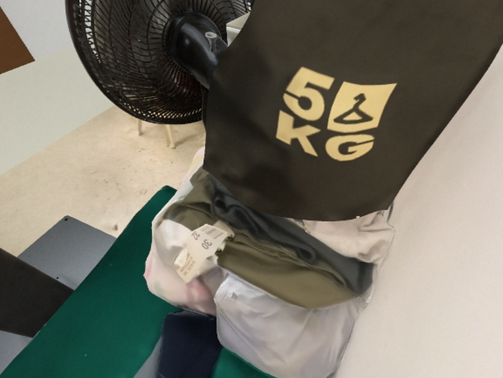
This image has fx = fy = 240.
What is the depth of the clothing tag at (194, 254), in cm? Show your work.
Physical size ≈ 8.2 cm
Opposite edges: (179, 276), (214, 226)
Size in the image = sqrt((214 - 179)^2 + (276 - 226)^2) = 61 px
Distance from the camera = focal length * physical size / size in the image = 240 * 8.2 / 61 = 32.3 cm
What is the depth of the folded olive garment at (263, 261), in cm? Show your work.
Physical size ≈ 25.4 cm
Opposite edges: (185, 196), (320, 309)
Size in the image = sqrt((320 - 185)^2 + (309 - 196)^2) = 176 px
Distance from the camera = focal length * physical size / size in the image = 240 * 25.4 / 176 = 34.6 cm
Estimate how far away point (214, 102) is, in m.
0.27
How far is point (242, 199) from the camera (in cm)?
33.0
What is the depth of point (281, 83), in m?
0.24
